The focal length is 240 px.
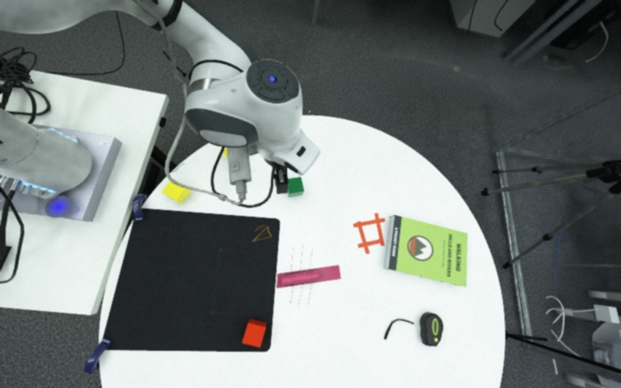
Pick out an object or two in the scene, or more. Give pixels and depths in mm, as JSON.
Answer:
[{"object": "tripod", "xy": [606, 170], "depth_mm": 962}, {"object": "red cube", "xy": [254, 327], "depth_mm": 619}, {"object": "black mat", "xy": [217, 259], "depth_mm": 699}, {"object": "blue clamp", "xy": [94, 364], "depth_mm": 578}, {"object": "black tape measure", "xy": [434, 329], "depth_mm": 698}, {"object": "magenta rolled strip", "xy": [310, 275], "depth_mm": 699}]

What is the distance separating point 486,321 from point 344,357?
0.478 m

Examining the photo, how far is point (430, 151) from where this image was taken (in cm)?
182.1

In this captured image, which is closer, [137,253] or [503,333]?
[137,253]

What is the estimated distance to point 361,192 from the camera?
81.9 cm

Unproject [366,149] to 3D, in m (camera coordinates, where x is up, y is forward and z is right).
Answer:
(0.165, 0.868, 0.206)

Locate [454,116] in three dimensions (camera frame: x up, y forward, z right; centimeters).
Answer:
(63.4, 194.5, 118.6)

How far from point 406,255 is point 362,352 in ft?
1.010

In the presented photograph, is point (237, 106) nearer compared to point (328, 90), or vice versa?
point (237, 106)

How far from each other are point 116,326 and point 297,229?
0.539 metres

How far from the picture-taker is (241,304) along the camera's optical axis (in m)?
0.675

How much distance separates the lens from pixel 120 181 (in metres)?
0.721

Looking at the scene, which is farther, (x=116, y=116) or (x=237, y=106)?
(x=116, y=116)

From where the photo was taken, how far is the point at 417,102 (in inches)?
76.13

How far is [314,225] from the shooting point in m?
0.766

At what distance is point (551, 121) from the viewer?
1506mm

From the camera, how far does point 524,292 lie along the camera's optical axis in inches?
61.37

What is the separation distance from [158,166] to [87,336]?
3.115ft
